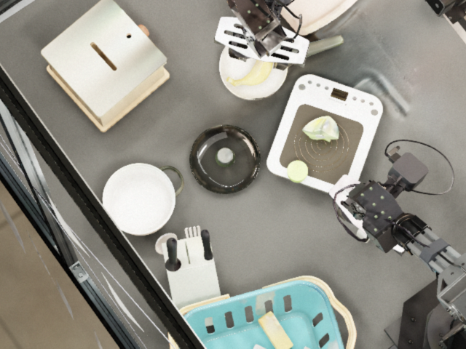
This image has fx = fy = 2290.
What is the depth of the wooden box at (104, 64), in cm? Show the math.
Actual size ≈ 17.2 cm
Edge pixels: (68, 95), (147, 29)
Apparent size = √((147 − 68)² + (95 − 29)²) = 103 px
Distance = focal length × actual size / apparent size = 2290 × 17.2 / 103 = 382.4 cm
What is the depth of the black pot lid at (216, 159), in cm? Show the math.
Actual size ≈ 11.5 cm
Edge pixels: (189, 159), (260, 159)
Apparent size = 260 − 189 = 71 px
Distance = focal length × actual size / apparent size = 2290 × 11.5 / 71 = 370.9 cm
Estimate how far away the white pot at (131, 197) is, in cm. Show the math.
Actual size ≈ 11.7 cm
Edge pixels: (102, 196), (175, 202)
Apparent size = √((175 − 102)² + (202 − 196)²) = 73 px
Distance = focal length × actual size / apparent size = 2290 × 11.7 / 73 = 367.0 cm
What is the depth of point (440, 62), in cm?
376.6
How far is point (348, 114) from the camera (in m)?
3.708
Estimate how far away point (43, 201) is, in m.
3.113
